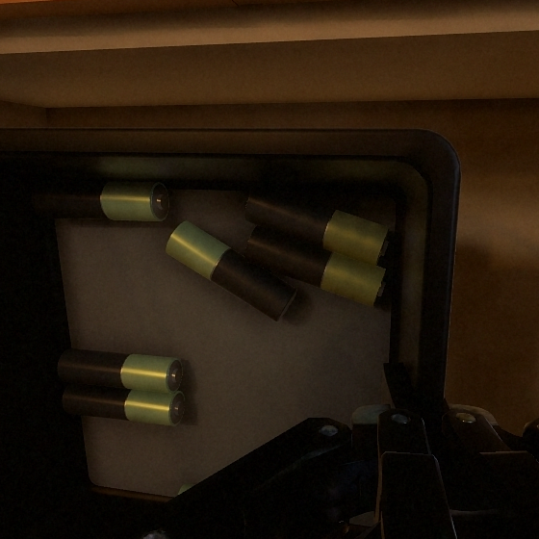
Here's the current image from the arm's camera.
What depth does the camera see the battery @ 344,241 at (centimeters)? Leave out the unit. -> 16.7
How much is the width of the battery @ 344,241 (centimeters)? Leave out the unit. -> 1.4
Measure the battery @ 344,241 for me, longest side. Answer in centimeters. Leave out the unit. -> 4.9
